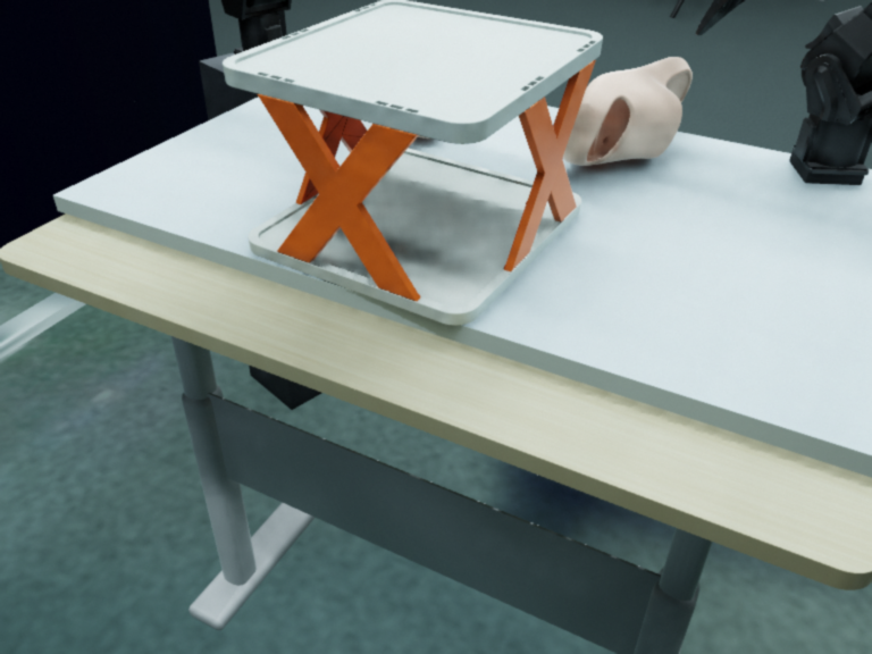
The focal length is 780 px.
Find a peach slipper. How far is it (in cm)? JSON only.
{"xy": [620, 117], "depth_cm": 89.0}
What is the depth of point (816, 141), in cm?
84.9
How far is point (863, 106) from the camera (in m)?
0.796
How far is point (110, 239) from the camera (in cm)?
79.0
